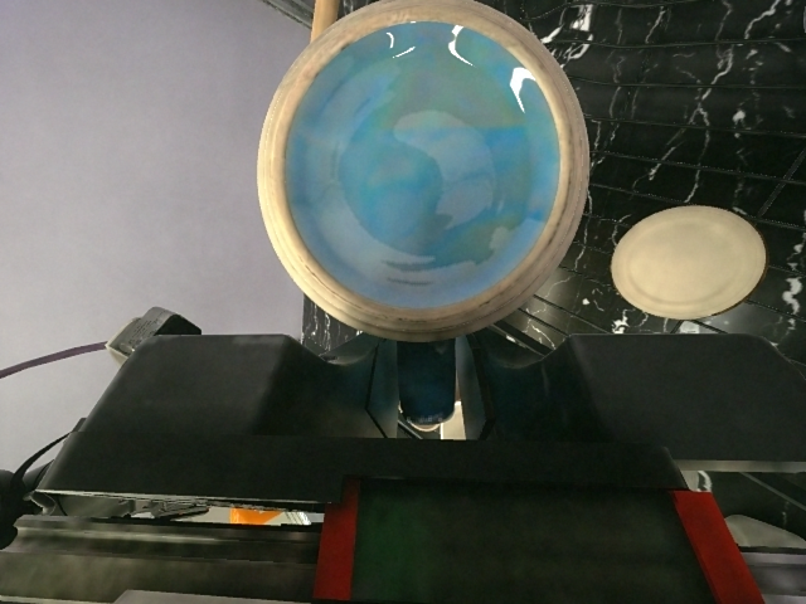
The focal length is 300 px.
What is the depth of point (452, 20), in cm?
6.5
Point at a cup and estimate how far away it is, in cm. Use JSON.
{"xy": [656, 267], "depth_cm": 18.0}
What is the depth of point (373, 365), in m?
0.082
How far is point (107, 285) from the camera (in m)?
0.530
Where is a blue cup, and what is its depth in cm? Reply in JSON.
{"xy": [384, 122], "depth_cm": 7.3}
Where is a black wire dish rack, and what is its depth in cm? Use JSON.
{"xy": [773, 195], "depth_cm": 20.0}
